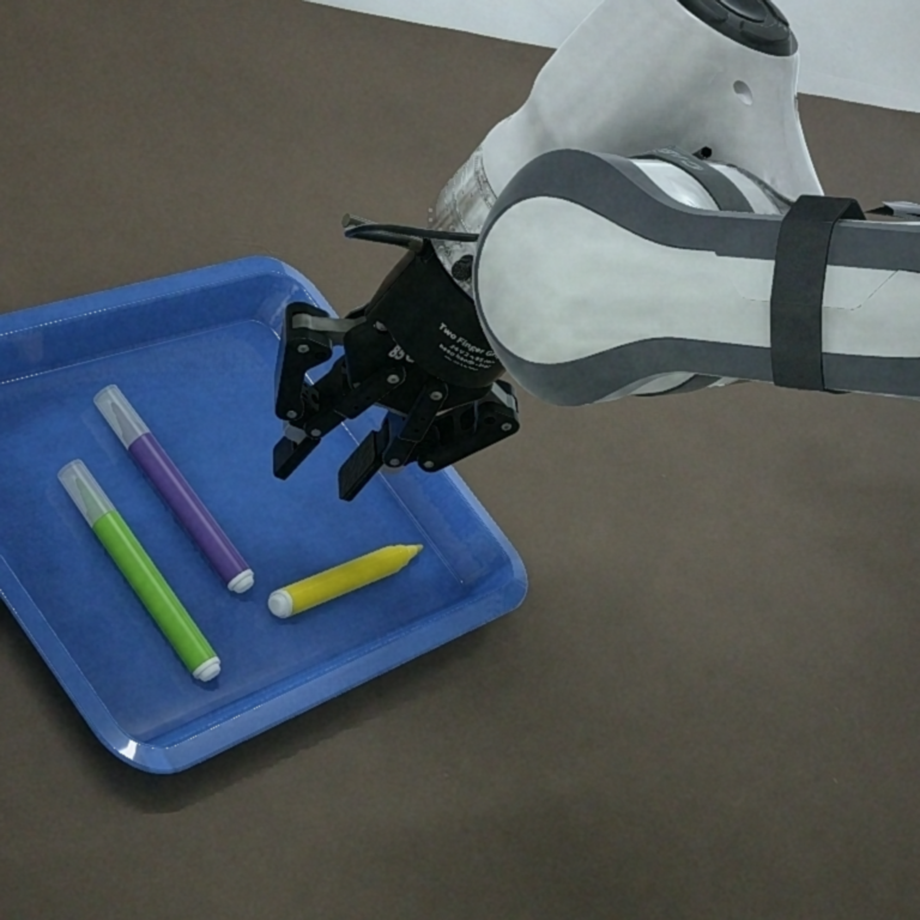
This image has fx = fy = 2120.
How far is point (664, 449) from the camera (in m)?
1.442
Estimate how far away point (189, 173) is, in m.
1.333
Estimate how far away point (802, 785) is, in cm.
130.0
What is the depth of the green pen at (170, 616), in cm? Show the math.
Actual size ~ 10.2 cm
Endpoints: (101, 516), (213, 677)
Size in the image = sqrt((213 - 101)**2 + (677 - 516)**2) = 196 px
Depth = focal length * actual size / size in the image = 2120 * 10.2 / 196 = 110.3 cm
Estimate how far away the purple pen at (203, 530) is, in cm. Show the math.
Actual size ~ 10.2 cm
Endpoints: (137, 438), (246, 589)
Size in the image = sqrt((246 - 137)**2 + (589 - 438)**2) = 186 px
Depth = focal length * actual size / size in the image = 2120 * 10.2 / 186 = 116.3 cm
